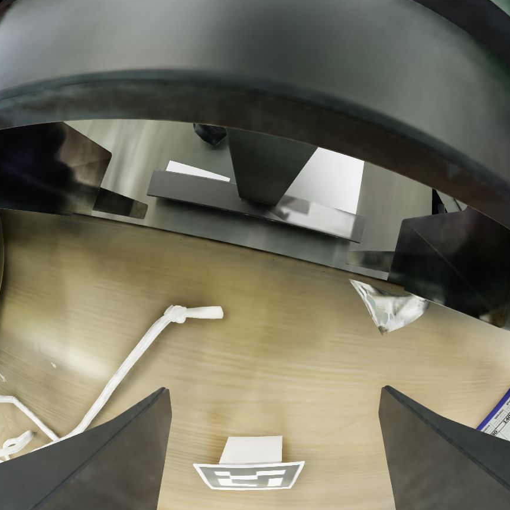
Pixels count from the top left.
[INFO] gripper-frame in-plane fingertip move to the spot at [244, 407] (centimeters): left: 1.8 / down: 3.9
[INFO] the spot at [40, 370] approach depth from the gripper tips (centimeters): 6.1
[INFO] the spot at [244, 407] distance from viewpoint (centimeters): 15.8
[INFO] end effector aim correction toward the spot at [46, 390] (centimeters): left: 17.8 / down: 4.4
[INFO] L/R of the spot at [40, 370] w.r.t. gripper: left
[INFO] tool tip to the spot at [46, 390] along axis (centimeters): 6.3
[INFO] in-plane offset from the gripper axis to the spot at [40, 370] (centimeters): left: 17.9 / down: 2.7
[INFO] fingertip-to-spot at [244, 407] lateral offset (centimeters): left: 1.8
